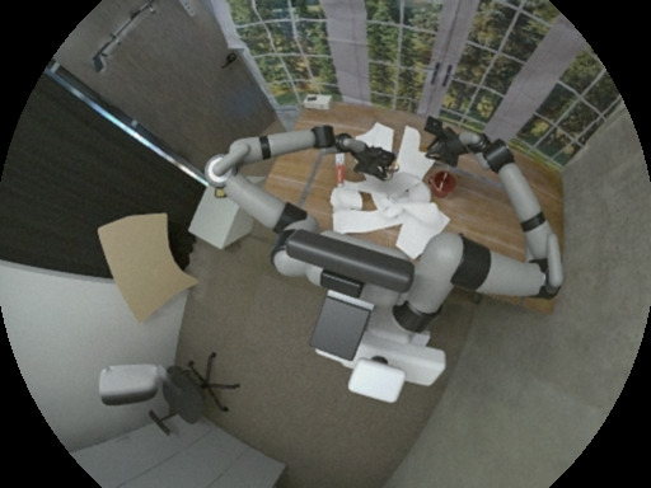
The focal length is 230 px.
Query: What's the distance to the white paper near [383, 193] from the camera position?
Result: The white paper near [383, 193] sits 87.6 centimeters from the camera.
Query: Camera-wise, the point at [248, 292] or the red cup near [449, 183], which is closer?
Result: Of the point at [248, 292] and the red cup near [449, 183], the lower depth value goes to the red cup near [449, 183].
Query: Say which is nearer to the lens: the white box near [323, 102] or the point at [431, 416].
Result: In the depth comparison of the white box near [323, 102] and the point at [431, 416], the closer one is the white box near [323, 102].
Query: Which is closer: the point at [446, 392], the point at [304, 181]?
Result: In the comparison between the point at [446, 392] and the point at [304, 181], the closer to the camera is the point at [304, 181].
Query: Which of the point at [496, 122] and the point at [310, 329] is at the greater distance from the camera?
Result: Depth comparison of the point at [496, 122] and the point at [310, 329]: the farther is the point at [310, 329].
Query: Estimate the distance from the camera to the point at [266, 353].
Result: From the lens, the point at [266, 353] is about 173.5 centimeters away.
